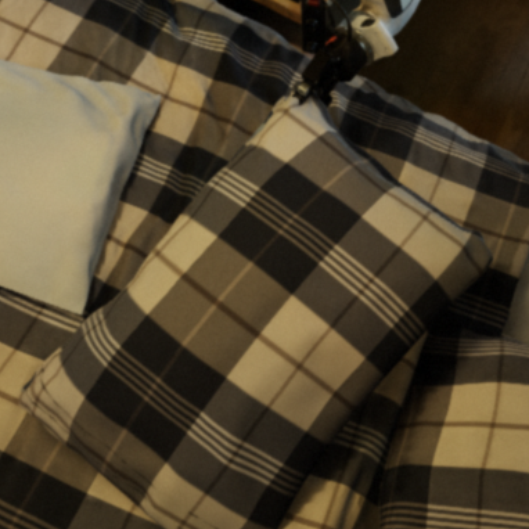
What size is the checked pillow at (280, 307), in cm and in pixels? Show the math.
Actual span ≈ 63.9 cm
Edge pixels: (123, 493), (393, 176)
Apparent span = √((393 - 123)² + (493 - 176)²) = 416 px
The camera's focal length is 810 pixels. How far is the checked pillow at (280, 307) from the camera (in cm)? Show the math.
Distance = focal length × actual span / apparent span = 810 × 63.9 / 416 = 124.4 cm
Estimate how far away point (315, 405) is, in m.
1.205
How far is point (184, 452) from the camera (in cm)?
117.7
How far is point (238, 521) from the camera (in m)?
1.200
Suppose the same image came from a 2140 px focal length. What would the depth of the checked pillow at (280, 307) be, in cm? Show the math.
Distance = focal length × actual span / apparent span = 2140 × 63.9 / 416 = 328.7 cm
